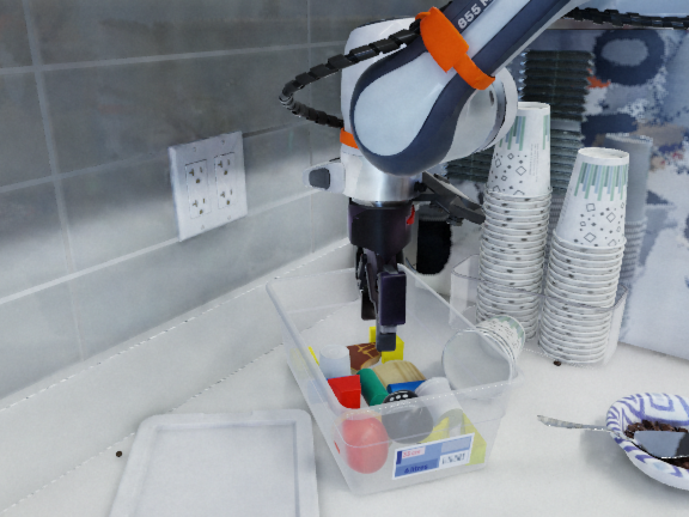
[request] Which of the spot at pixel (12, 61) and the metal cake server near (644, 439) is at the front, depth-wise?
[reply] spot at pixel (12, 61)
[request] closer to camera: the clear cup holder near (590, 354) or the spot at pixel (215, 75)?
[reply] spot at pixel (215, 75)
[request] Estimate depth: the spot at pixel (584, 247). I need it in inches.
[reply] 32.8
[request] Looking at this photo, what's the depth of the spot at pixel (293, 423)? I need it in inches.
[reply] 29.4
[request] How far back from the lens is the spot at pixel (157, 491)? I need it in inches.
[reply] 25.3
